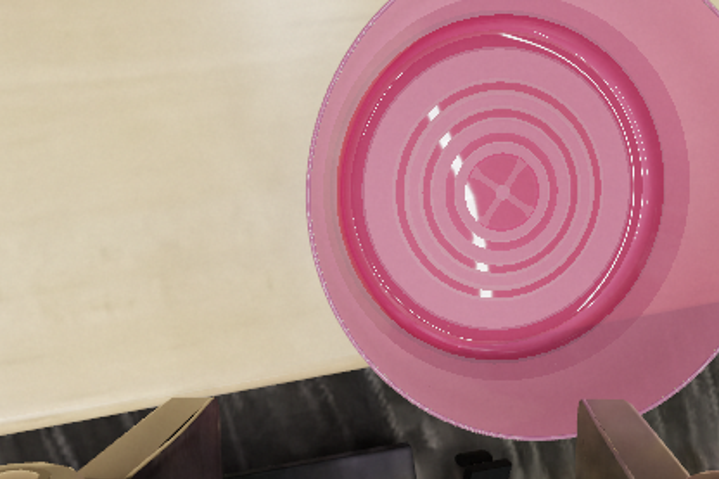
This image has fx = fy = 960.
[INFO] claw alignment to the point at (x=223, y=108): 5.1 cm left; 5.6 cm up.
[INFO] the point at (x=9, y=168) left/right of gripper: Left.
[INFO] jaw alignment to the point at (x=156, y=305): 7.0 cm left; 0.4 cm up.
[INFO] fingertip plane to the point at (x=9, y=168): 12.3 cm.
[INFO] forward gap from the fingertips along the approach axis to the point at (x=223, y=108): 13.5 cm.
